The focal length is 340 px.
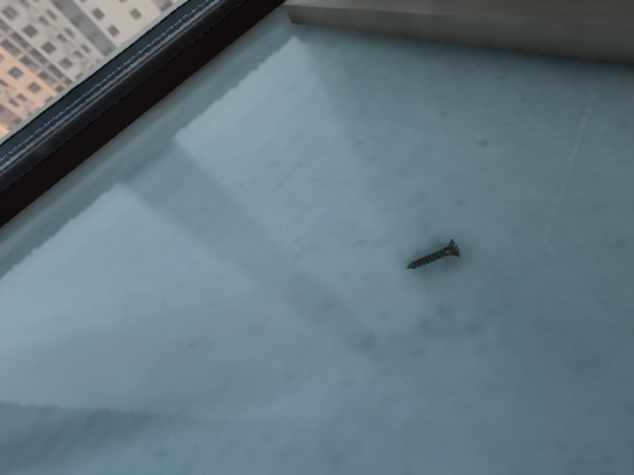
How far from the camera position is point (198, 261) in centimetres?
19.7

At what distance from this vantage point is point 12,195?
0.31 m

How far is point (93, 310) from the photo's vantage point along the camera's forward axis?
0.21 meters

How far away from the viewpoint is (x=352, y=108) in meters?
0.21

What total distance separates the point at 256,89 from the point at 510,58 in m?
0.18

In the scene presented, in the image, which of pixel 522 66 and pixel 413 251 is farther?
pixel 522 66

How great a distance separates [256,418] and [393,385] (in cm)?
5.7

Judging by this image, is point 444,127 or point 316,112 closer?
point 444,127

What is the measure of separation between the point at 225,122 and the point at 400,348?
21.4 centimetres

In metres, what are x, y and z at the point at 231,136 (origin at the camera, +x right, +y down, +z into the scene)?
(-0.061, -0.074, 0.250)

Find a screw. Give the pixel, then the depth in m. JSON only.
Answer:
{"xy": [436, 254], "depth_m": 0.135}

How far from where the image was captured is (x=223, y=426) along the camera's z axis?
14.1 cm

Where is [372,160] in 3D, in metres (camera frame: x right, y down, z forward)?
(0.031, -0.042, 0.182)

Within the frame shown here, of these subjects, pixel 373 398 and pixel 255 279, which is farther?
pixel 255 279

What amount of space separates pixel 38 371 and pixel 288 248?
0.532 ft

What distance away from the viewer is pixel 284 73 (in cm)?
26.6

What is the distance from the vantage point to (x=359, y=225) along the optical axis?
16.4 cm

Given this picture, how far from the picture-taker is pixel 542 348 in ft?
0.35
